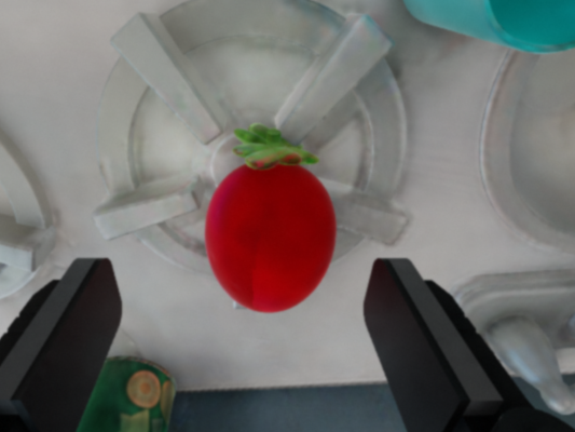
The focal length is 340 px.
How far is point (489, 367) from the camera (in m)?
0.060
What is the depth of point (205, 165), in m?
0.150
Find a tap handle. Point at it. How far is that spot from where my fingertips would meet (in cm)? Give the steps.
Where the fingertips would meet: pixel (242, 285), depth ≈ 8.8 cm
Tap handle: pixel (530, 365), depth ≈ 16.8 cm
Ahead = object depth - fingertip depth = 16.8 - 8.8 = 8.0 cm
Right of the fingertips ≈ 14.2 cm
Down from the fingertips ≈ 5.6 cm
Straight-line distance = √(ahead² + right² + down²) = √(8.0² + 14.2² + 5.6²) = 17.2 cm
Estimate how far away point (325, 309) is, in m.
0.198
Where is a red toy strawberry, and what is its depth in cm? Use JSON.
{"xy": [249, 251], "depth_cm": 10.2}
